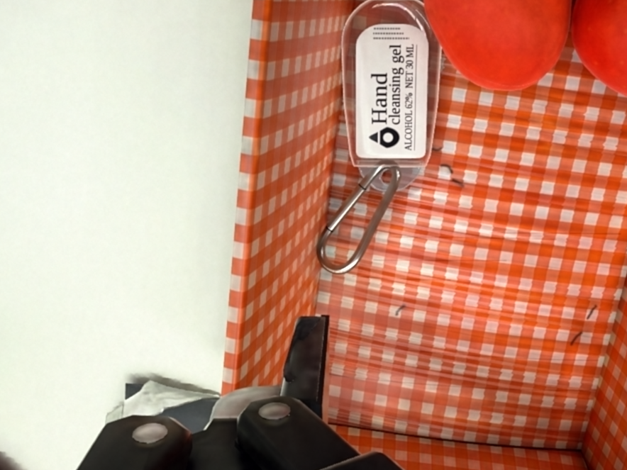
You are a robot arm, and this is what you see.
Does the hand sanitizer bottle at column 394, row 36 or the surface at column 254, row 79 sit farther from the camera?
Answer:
hand sanitizer bottle at column 394, row 36
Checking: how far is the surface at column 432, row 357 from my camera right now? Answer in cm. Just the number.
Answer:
32.4
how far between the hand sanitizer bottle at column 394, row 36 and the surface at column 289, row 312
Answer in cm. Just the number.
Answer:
10.7
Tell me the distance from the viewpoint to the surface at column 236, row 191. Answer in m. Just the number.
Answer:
0.322
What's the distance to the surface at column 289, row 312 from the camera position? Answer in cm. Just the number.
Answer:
27.9
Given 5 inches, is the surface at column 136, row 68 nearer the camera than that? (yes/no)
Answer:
No.
